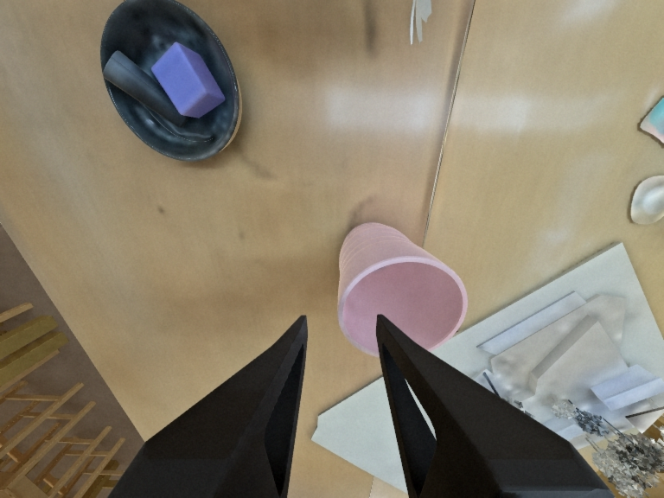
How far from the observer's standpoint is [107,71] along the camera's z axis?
0.404 ft

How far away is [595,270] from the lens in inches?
8.48

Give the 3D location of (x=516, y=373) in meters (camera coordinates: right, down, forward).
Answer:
(0.258, 0.174, 0.276)

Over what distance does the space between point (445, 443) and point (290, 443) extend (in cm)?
6.0

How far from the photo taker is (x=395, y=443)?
0.358 m

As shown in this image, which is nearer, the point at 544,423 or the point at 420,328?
the point at 420,328

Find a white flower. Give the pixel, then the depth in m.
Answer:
(426, 4), 0.102 m

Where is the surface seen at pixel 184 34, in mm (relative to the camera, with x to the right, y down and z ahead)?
(-100, -146, 134)

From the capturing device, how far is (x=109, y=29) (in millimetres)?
123

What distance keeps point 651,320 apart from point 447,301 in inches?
13.40

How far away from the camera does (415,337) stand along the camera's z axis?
0.463 ft

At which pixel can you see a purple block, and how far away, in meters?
(194, 82), 0.132 meters

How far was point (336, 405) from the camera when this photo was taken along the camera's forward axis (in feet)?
1.043

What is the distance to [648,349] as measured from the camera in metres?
0.260

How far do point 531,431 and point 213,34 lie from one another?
8.83 inches

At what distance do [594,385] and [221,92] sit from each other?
548 millimetres

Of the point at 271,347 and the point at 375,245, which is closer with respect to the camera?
the point at 271,347

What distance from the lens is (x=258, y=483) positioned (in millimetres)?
48

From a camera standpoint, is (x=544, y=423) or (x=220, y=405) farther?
(x=544, y=423)
